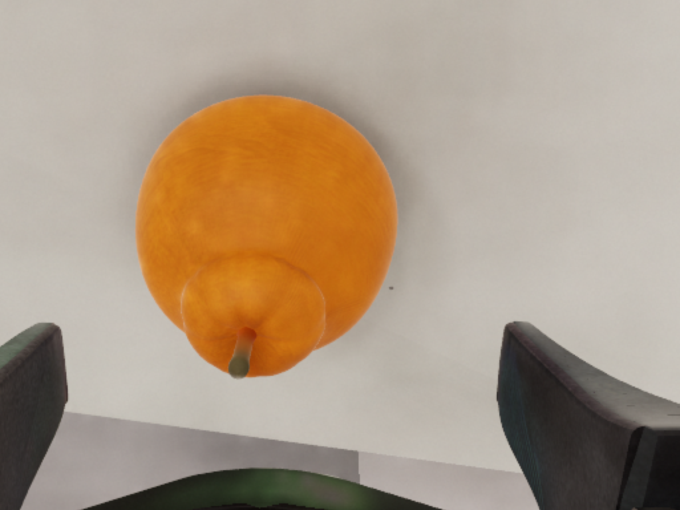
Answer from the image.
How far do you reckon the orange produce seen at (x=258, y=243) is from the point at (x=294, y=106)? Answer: ~4.6 cm
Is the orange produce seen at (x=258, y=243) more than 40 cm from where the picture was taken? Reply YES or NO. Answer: NO
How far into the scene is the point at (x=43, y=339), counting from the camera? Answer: ~17.4 cm
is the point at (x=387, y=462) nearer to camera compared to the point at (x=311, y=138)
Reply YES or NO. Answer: NO
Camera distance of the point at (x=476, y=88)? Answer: ~27.2 cm
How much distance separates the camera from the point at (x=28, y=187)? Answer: ~28.9 cm
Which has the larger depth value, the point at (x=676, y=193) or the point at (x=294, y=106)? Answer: the point at (x=676, y=193)
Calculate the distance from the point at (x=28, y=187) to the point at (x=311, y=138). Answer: ~11.1 cm
